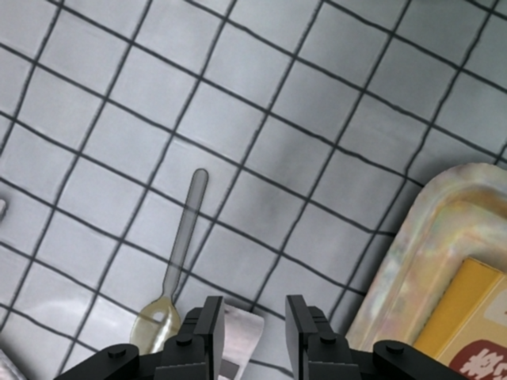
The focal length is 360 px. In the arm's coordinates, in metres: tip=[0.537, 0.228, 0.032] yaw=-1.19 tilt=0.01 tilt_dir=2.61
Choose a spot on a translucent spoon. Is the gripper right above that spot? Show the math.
Translucent spoon: pixel (155, 332)
Going straight down, the gripper lands at: (254, 263)
Gap right in the picture ≈ -0.065 m
Gap up in the picture ≈ -0.043 m
Picture right, in the arm's axes = (cos(yaw), sin(yaw)) = (cos(-1.19), sin(-1.19)) = (0.372, -0.928)
Picture up, in the arm's axes = (-sin(yaw), cos(yaw)) = (0.928, 0.372)
Move = gap right · picture right + gap up · picture up = -0.065 · (0.372, -0.928) + (-0.043) · (0.928, 0.372) = (-0.064, 0.044) m
Goal = tip + move = (0.537, 0.228) + (-0.064, 0.044) = (0.473, 0.272) m
Length of the move = √((-0.064)² + 0.044²) = 0.078 m
Lined up (within 0.02 m)? 0.078 ≥ 0.02, so no
